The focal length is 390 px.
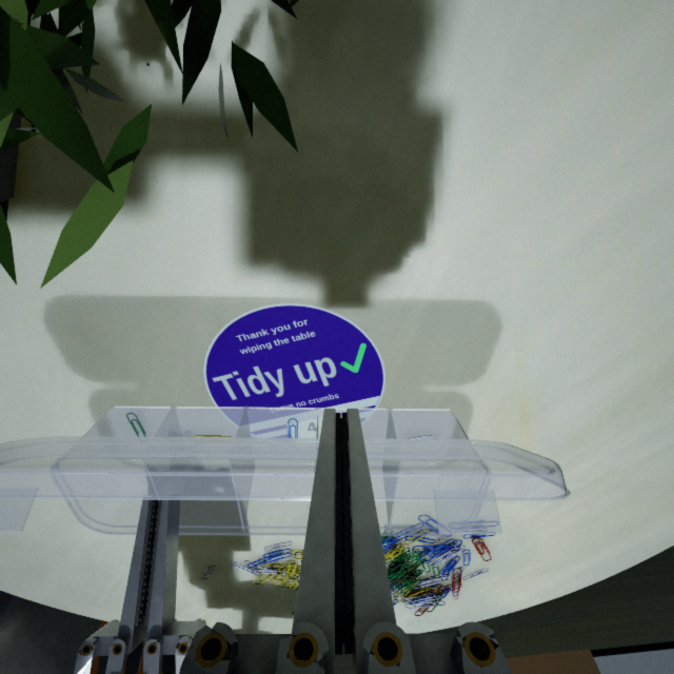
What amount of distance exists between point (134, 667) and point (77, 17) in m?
0.338

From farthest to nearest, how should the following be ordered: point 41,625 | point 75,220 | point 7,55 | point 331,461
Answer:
point 41,625, point 331,461, point 75,220, point 7,55

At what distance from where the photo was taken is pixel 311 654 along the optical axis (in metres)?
0.079

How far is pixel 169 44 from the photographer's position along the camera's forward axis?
0.213ft

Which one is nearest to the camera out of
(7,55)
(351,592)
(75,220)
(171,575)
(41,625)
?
(7,55)

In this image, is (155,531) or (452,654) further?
(155,531)

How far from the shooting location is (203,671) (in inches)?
2.96

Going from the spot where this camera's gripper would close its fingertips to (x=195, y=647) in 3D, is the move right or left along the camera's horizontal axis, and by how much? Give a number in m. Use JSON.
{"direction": "left", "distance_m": 0.030}

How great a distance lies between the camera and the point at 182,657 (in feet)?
0.766

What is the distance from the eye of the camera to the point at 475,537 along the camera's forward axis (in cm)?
39.0

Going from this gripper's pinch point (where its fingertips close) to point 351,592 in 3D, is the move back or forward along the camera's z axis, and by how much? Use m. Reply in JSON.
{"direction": "back", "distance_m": 0.064}

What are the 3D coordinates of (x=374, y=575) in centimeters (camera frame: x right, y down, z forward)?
(0.9, 5.8, 9.6)

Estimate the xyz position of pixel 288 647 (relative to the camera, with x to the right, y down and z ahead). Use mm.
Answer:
(-10, 62, 79)

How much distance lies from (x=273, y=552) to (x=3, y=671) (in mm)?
347

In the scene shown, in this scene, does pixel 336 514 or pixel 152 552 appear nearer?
pixel 336 514

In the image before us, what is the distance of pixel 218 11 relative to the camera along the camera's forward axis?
0.070m

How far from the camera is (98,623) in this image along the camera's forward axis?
0.556 meters

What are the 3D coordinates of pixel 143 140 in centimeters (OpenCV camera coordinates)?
(-3.5, -3.6, 7.1)

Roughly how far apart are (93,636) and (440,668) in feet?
0.854

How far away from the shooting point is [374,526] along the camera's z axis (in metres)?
0.108

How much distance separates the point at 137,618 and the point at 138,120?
0.289 m

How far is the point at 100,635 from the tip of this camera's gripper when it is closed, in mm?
222

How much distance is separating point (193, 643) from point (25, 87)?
9.5 centimetres

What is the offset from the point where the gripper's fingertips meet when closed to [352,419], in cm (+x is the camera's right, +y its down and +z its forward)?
(0.4, -0.8, -0.9)

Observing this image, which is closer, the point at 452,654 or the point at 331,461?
the point at 452,654

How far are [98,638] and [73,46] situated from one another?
0.309 meters

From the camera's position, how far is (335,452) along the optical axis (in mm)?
134
